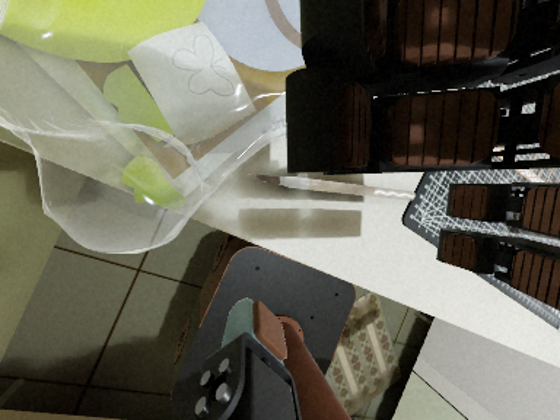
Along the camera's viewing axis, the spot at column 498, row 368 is 35.4 inches out.
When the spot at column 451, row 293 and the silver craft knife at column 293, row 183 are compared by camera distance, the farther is the spot at column 451, row 293.
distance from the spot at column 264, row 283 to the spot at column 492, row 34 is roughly 25.6 inches
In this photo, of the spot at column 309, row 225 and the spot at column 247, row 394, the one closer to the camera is the spot at column 247, row 394.
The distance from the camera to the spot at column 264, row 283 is 25.2 inches.
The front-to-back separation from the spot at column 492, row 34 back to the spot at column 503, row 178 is 7.1 inches.
